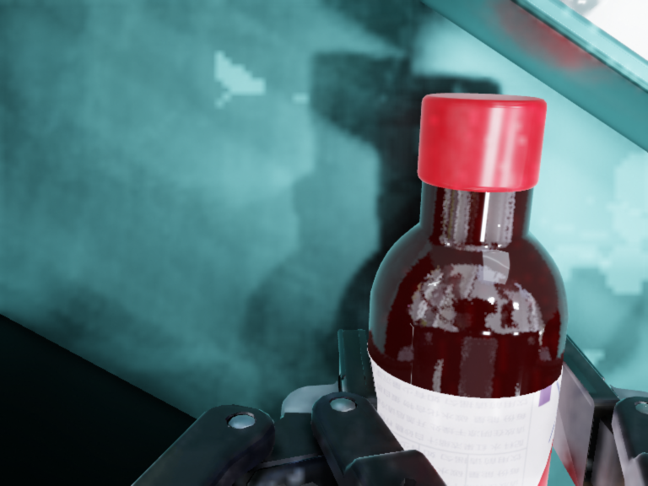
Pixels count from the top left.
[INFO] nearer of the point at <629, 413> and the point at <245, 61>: point at <629, 413>
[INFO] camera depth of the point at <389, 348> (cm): 13.8
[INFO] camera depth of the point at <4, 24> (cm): 15.4
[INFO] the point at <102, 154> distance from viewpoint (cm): 16.2
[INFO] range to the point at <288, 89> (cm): 15.7
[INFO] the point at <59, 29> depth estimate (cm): 15.4
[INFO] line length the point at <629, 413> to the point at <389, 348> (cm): 4.7
